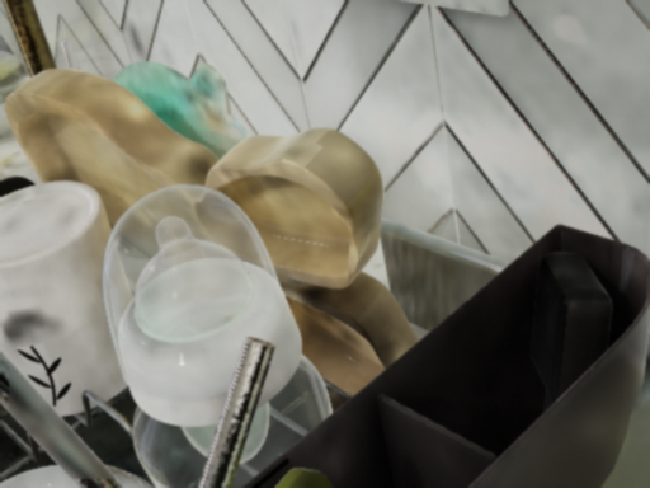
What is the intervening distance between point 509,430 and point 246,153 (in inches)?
5.84

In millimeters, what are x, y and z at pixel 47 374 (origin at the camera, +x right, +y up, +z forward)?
(-140, -66, 447)

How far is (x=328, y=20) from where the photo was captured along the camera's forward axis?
0.616 m

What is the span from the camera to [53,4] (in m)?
0.999

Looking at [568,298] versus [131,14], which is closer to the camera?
[568,298]

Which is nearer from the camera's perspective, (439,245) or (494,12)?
(439,245)

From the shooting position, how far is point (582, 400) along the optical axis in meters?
0.262

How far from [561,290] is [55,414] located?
16.8 centimetres

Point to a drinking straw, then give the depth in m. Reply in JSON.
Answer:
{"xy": [240, 398], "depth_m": 0.217}

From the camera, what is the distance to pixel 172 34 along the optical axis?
0.810 m

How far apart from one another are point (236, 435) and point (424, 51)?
1.264 ft

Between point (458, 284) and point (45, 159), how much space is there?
234 millimetres

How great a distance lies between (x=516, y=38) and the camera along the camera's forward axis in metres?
0.491

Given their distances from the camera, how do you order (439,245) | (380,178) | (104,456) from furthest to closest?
(104,456)
(439,245)
(380,178)

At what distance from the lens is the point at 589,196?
50.3cm

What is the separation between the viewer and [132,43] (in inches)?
34.85

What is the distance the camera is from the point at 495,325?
315 millimetres

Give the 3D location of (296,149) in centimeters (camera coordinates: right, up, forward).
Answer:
(-1.0, 3.4, 31.8)
